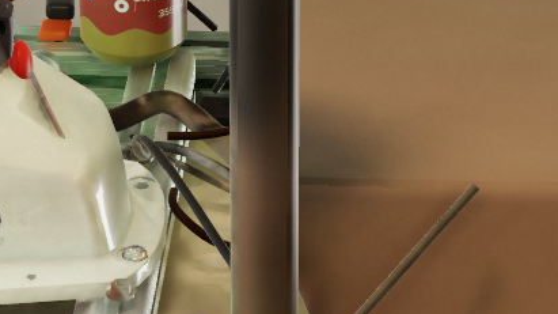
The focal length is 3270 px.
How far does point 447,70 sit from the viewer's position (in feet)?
5.264

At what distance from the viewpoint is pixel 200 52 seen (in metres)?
1.962

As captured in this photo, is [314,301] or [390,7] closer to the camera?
[314,301]

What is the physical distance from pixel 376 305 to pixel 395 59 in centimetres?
23.2

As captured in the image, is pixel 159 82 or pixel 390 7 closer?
pixel 390 7

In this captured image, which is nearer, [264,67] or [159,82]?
[264,67]

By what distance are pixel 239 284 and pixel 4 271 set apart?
29.6cm

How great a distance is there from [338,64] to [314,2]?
8.5cm

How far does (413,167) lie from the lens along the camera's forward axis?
1495 mm

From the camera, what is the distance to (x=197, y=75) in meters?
1.963

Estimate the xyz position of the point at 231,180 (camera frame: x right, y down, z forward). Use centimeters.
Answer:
(-2.1, 1.0, 142.3)

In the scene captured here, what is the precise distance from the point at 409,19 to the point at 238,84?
28.7 cm

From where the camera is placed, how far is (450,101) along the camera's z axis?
5.145 feet

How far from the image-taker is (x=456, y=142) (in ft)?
4.997

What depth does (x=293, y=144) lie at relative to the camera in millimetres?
1410

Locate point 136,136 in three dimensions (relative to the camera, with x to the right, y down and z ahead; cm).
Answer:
(-7.5, -1.1, 171.1)

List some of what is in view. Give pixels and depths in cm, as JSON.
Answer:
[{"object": "red soda can", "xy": [118, 0], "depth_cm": 191.5}]

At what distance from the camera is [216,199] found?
1881 mm
